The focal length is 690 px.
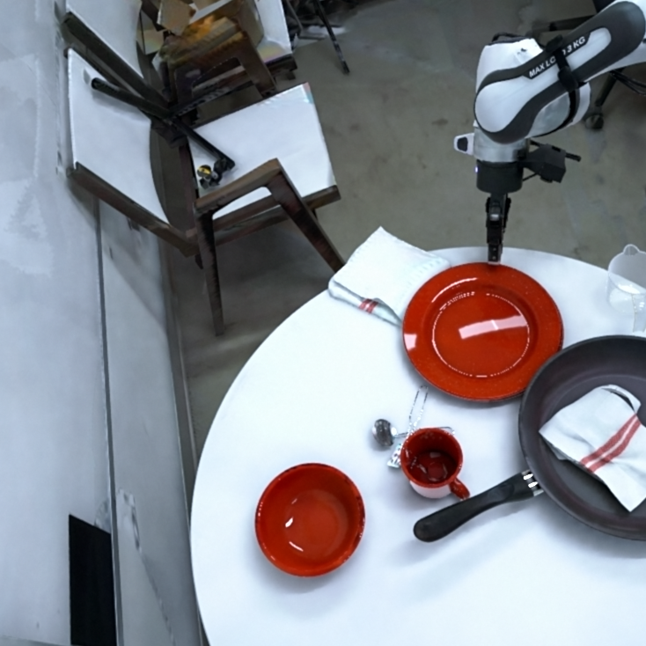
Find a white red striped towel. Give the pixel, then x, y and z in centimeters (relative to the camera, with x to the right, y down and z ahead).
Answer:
[623,467], at (43.9, 21.1, 101.2)

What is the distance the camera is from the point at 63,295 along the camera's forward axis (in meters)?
1.40

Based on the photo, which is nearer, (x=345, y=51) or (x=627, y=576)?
(x=627, y=576)

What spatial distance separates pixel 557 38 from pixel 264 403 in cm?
71.6

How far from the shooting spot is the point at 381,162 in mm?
2373

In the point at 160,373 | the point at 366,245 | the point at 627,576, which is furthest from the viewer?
the point at 160,373

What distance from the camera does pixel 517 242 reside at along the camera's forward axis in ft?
6.95

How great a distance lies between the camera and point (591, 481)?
1.03 meters

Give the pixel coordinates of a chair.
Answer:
[99, 126]

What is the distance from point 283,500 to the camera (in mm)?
1087

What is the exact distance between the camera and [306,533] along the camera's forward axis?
1.07 m

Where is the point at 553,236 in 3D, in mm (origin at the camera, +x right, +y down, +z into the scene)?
(699, -263, 2104)

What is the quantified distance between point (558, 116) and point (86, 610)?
1.06m

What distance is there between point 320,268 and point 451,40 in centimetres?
108.8

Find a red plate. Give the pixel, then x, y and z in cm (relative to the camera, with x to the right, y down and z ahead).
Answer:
(448,332), at (21.4, 1.6, 118.5)

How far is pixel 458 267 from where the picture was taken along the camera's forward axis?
1219 millimetres

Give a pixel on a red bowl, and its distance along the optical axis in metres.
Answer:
[307,538], 1.070 metres

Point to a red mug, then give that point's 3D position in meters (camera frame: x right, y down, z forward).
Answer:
(429, 441), at (0.165, 0.183, 1.073)

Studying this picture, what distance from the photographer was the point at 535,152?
1124 mm

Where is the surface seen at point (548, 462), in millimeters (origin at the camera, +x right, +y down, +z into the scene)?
(343, 212, 1054)

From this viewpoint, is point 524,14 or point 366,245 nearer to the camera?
point 366,245

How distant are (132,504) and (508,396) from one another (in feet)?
2.74
